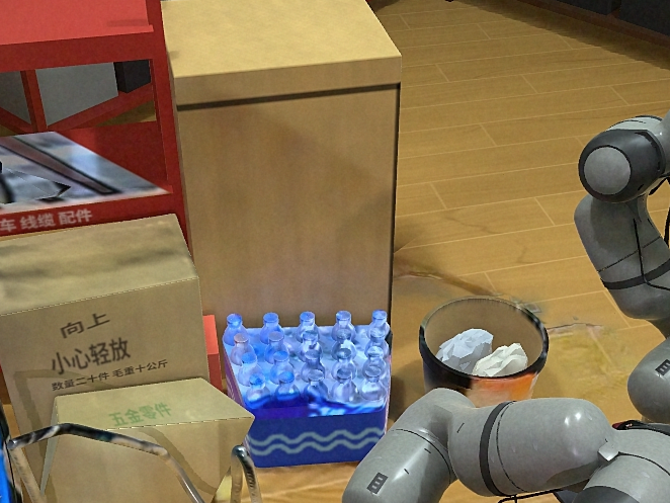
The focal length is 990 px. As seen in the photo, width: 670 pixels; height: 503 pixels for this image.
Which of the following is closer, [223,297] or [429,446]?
[429,446]

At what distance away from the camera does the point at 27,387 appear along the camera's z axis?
181.3cm

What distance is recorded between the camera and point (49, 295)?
1750 millimetres

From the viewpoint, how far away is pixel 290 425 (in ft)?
6.454

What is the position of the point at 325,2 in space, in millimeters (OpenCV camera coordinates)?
(-19, -512, 2069)

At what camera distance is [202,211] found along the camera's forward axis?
1973 millimetres

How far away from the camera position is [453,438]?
120.8 centimetres

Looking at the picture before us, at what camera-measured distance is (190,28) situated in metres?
1.960

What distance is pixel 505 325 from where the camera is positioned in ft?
7.266

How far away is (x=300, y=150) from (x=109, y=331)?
1.637ft

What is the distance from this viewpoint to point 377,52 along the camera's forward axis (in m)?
1.880

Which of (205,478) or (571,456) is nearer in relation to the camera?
(571,456)

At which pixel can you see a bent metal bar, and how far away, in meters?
[19, 459], 1.543 meters

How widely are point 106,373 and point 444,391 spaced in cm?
75.1

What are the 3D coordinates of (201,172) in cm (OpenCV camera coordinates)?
(-25.4, -15.1, 192.2)

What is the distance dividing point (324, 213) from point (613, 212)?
0.728 m

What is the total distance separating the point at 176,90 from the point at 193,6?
1.026 feet

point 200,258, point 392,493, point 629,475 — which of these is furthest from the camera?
point 200,258
